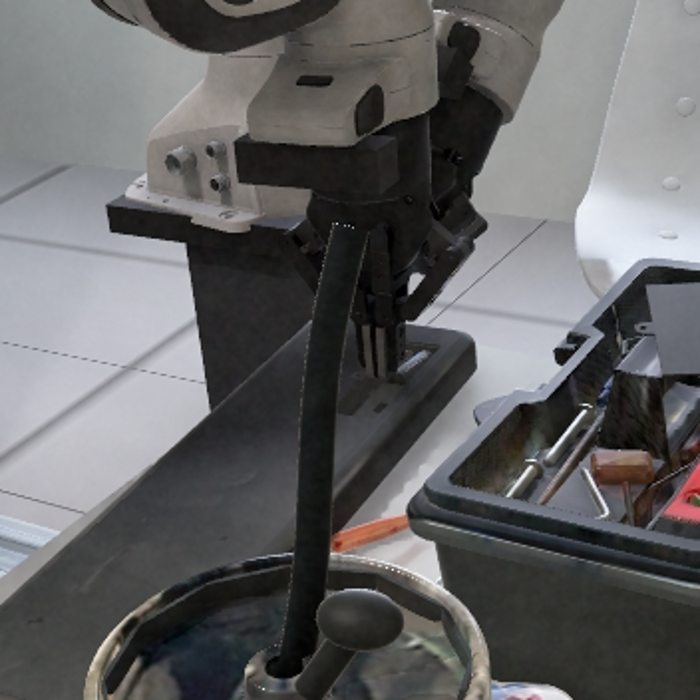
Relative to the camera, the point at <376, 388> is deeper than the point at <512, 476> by 245 mm.
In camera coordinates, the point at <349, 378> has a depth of 1016 mm.
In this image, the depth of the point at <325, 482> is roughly 373 mm.
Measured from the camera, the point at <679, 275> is 940 mm away.
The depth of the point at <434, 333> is 1067 mm.
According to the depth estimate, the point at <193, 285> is 1391 mm from the camera.
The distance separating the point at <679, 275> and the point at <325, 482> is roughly 608 mm.
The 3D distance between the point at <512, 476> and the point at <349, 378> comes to 247 mm.
